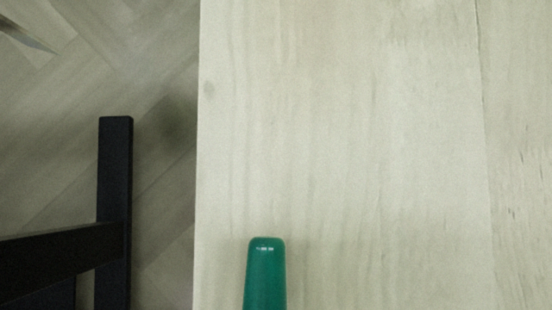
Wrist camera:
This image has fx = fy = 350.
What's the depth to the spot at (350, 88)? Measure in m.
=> 0.171 metres
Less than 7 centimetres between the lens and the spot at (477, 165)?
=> no
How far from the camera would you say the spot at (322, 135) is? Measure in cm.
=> 16.8 centimetres
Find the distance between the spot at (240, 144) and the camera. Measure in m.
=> 0.168 metres
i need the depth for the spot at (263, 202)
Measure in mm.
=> 165 millimetres
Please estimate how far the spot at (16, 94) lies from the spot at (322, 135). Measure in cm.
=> 101.3 centimetres
